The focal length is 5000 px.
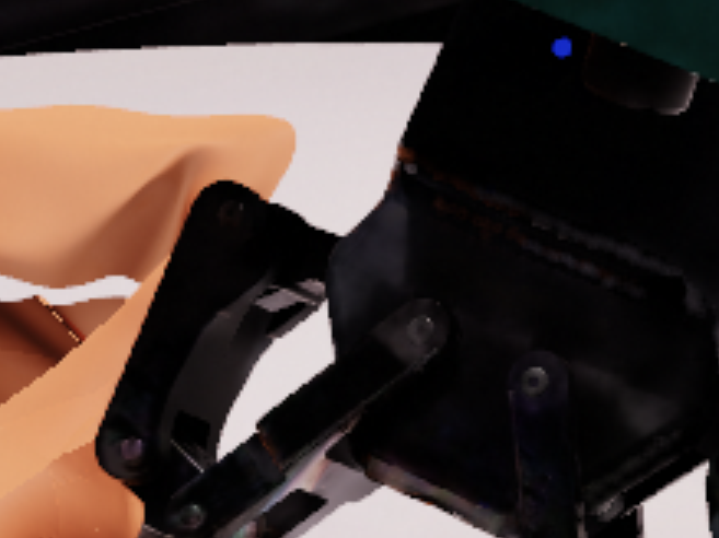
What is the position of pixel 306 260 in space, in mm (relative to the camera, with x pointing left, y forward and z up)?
(10, 946, 2)

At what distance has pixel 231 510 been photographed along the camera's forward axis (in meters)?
0.933

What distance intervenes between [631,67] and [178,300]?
139mm

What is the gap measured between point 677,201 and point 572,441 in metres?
0.048

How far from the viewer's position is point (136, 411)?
0.945 meters

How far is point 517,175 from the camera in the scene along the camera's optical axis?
0.895 m

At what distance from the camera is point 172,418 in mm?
947

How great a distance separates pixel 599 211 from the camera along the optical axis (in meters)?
0.891

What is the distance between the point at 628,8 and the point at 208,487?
0.508 feet

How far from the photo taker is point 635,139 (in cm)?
89.1

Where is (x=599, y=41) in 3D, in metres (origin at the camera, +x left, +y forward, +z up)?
(-0.040, 0.844, 0.038)

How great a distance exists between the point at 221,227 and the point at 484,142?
0.069 metres

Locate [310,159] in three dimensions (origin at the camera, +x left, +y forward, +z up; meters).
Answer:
(0.015, 1.474, 0.032)

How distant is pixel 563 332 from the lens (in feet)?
2.998

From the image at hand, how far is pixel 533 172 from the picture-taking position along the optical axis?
89.4 centimetres

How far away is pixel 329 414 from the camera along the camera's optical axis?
0.923 meters
